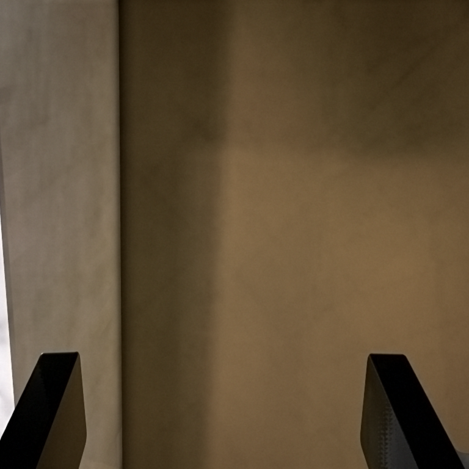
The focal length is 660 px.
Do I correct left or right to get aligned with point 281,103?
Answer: right
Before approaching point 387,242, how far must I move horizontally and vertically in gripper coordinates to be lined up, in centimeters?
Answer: right: 9.1 centimeters, down: 5.2 centimeters
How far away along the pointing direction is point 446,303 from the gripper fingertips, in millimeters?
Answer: 210 millimeters
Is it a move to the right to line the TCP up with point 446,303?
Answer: yes
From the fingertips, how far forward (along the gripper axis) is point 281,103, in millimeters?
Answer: 225 millimeters
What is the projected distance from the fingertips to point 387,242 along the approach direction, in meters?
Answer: 0.216 meters
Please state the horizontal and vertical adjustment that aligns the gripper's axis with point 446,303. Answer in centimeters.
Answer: right: 12.5 centimeters, down: 8.6 centimeters
